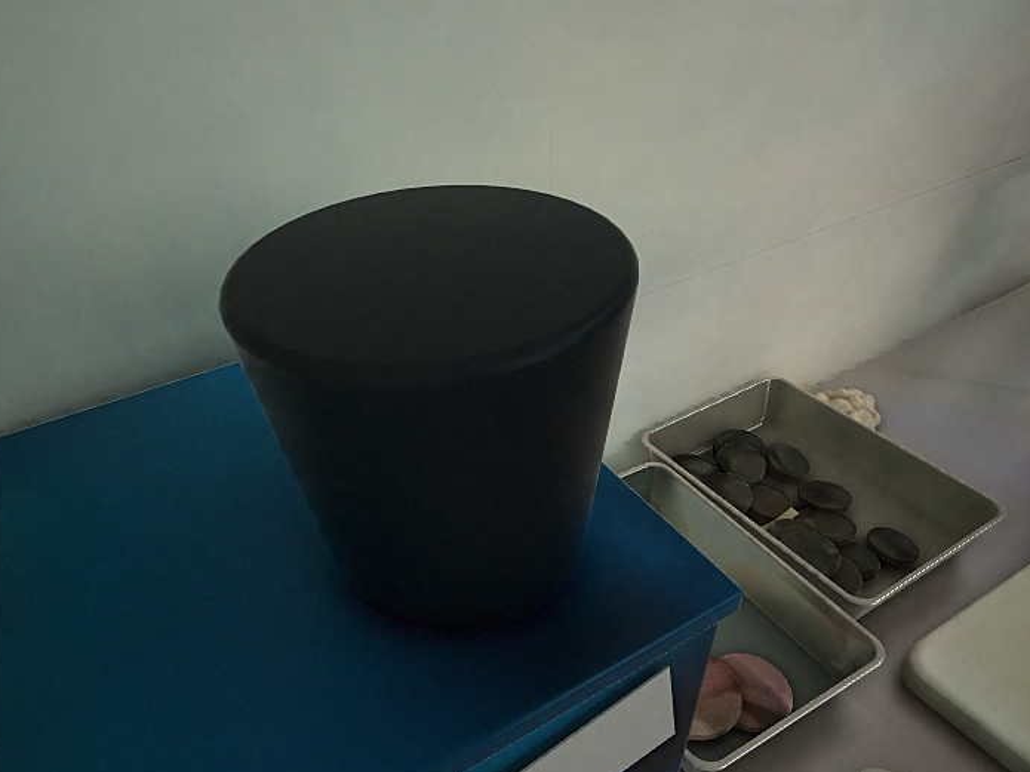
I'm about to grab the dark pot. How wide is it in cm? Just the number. 12
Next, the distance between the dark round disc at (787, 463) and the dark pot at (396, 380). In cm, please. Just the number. 64
